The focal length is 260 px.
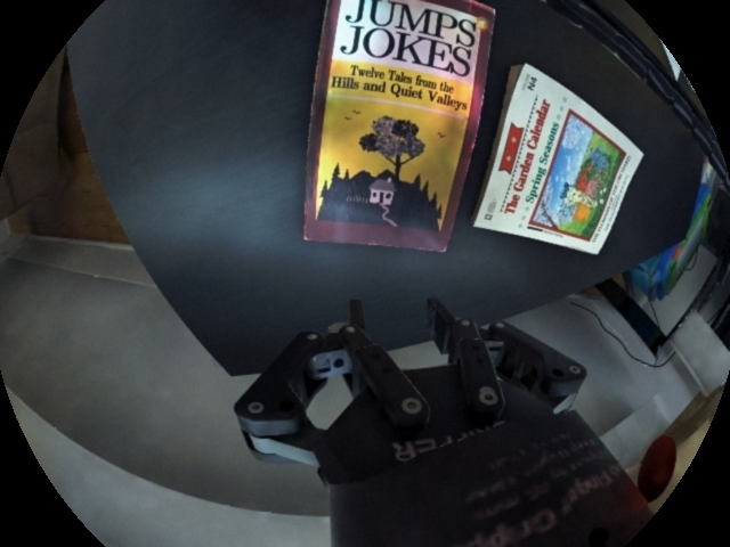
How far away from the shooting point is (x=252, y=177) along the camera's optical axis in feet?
0.53

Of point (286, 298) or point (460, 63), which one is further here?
point (286, 298)

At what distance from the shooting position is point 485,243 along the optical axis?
21.1 cm

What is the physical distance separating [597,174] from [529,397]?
22.9 cm

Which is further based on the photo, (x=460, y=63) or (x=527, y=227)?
(x=527, y=227)

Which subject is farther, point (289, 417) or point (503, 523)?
point (289, 417)

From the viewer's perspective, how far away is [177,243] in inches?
7.19

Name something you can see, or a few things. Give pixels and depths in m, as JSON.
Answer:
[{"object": "book", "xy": [567, 202], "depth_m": 0.179}]

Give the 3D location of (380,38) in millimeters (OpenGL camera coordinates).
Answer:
(9, 137, -107)

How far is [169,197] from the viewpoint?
16.0cm

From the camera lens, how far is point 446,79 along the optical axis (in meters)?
0.12

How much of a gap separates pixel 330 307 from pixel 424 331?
0.343ft

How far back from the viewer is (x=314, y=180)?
0.16m

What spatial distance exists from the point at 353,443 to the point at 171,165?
0.21 m

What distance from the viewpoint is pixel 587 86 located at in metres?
0.12

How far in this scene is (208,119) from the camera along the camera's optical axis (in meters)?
0.13

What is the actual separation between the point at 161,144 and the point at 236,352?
0.23 metres

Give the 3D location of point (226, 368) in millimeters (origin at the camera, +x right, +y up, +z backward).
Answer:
(-175, -120, -282)
